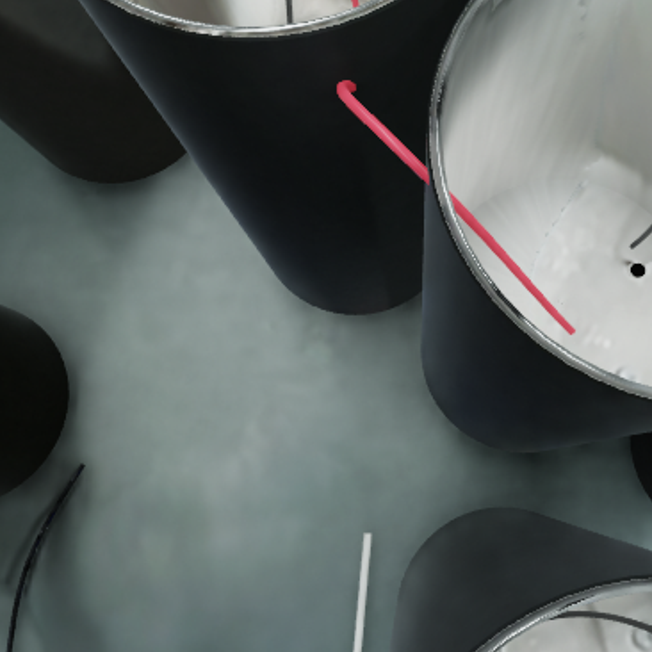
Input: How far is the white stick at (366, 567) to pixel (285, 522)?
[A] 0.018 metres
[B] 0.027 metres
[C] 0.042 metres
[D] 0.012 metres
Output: [C]
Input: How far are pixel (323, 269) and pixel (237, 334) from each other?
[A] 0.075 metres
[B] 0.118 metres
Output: [A]
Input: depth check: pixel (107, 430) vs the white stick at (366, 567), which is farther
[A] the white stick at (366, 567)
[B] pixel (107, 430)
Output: [B]
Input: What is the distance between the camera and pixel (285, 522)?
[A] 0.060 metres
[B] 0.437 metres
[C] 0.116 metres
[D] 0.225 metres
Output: [D]
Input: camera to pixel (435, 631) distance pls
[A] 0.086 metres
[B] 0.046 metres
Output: [A]
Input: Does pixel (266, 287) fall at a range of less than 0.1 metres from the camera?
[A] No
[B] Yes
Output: [A]
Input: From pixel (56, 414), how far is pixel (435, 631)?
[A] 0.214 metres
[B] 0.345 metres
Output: [A]
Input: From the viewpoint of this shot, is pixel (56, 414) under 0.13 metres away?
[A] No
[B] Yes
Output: [A]
